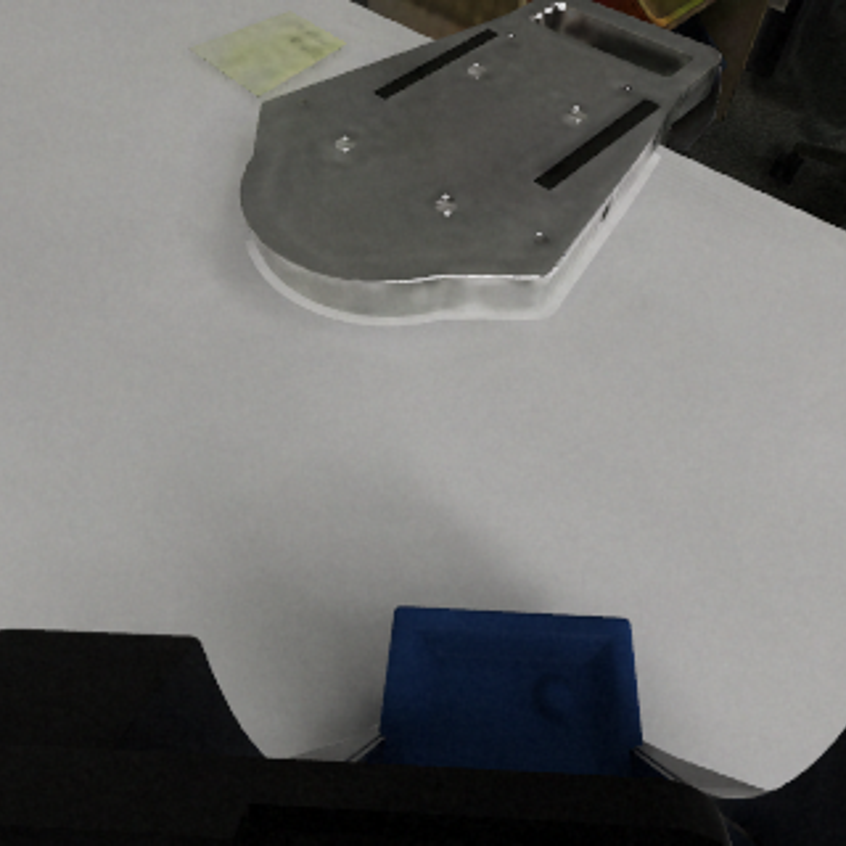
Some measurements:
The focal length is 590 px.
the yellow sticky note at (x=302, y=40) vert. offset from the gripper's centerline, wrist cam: 207 millimeters up
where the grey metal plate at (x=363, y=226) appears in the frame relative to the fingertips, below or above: above
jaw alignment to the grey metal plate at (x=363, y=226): 63 millimeters to the left and 107 millimeters up
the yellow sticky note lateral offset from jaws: 134 millimeters to the left
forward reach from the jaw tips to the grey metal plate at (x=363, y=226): 165 millimeters
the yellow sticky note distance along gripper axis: 341 millimeters
